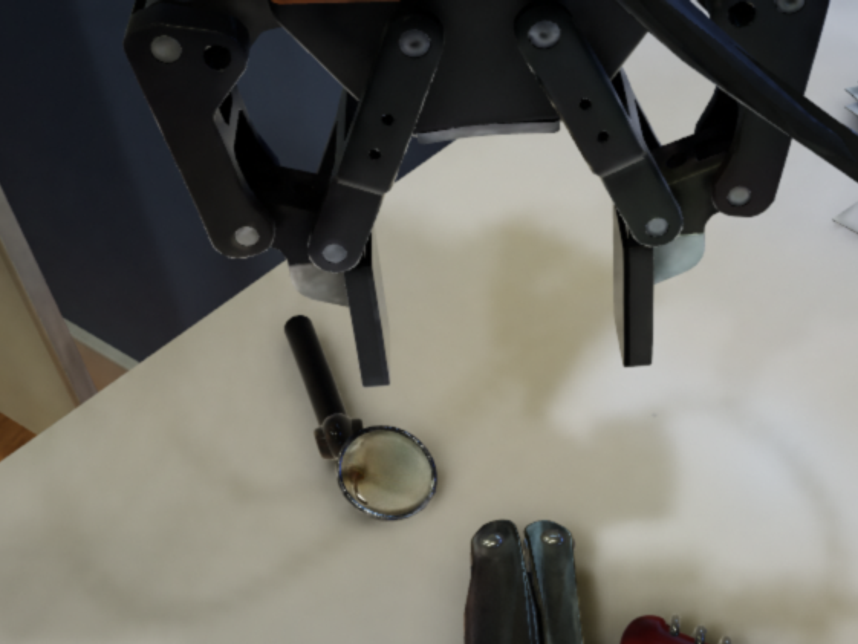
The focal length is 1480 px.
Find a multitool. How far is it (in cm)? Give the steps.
Position in the image: (539, 578)
Endpoints: (468, 590), (577, 590)
Span in the image = 577 − 468 = 109 px
Real span ≈ 3.1 cm
Depth = focal length × real span ÷ span in the image = 1480 × 3.1 ÷ 109 = 42.1 cm
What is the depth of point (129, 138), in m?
1.268
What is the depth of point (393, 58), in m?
0.292
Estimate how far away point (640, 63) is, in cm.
66.1
